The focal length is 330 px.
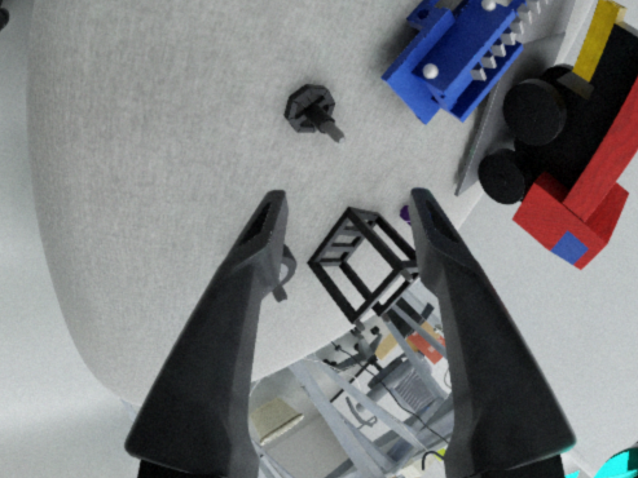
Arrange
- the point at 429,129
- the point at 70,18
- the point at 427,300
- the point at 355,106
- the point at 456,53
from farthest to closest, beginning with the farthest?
1. the point at 427,300
2. the point at 429,129
3. the point at 355,106
4. the point at 456,53
5. the point at 70,18

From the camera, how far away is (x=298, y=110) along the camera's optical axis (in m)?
0.12

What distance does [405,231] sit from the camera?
0.27m

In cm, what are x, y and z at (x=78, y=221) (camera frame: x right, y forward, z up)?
(-11.2, 12.7, 0.6)

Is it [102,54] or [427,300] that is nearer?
[102,54]

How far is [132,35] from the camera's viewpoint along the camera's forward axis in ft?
0.27

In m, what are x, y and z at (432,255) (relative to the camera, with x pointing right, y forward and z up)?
(0.027, 0.075, -0.004)

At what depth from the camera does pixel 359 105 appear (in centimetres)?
13.8

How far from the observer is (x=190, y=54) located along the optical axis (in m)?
0.09

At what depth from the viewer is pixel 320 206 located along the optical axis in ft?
0.58

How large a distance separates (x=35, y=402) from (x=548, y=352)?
1.28 metres

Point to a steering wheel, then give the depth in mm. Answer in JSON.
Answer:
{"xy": [321, 118], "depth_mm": 115}

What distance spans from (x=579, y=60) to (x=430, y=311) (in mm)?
670

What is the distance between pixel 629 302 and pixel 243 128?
0.70 metres

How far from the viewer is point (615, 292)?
44.5 centimetres

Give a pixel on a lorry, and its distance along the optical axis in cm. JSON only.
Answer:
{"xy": [542, 128], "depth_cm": 17.2}

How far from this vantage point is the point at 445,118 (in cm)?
17.9

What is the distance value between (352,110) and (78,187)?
0.413 ft

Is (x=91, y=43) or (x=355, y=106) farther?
(x=355, y=106)
